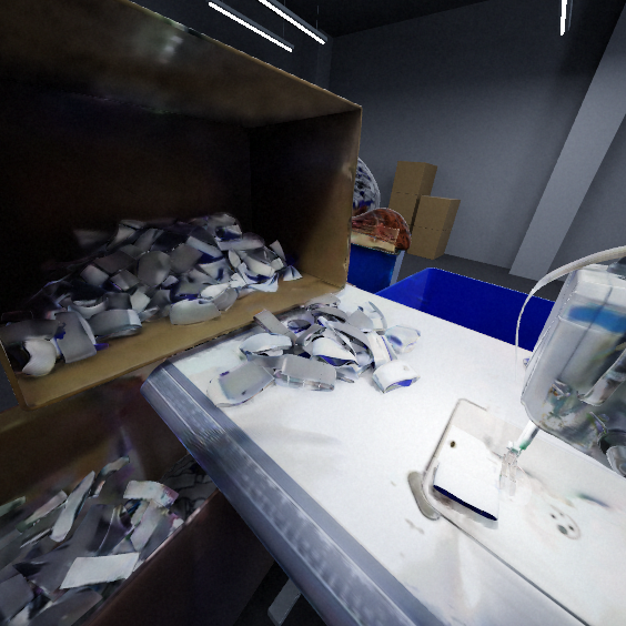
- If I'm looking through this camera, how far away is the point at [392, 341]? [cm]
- 51.1 cm
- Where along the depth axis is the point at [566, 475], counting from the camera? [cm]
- 32.6 cm
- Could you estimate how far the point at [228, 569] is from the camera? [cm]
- 54.7 cm
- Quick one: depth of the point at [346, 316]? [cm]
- 55.4 cm
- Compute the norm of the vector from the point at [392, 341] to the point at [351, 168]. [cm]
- 39.6 cm
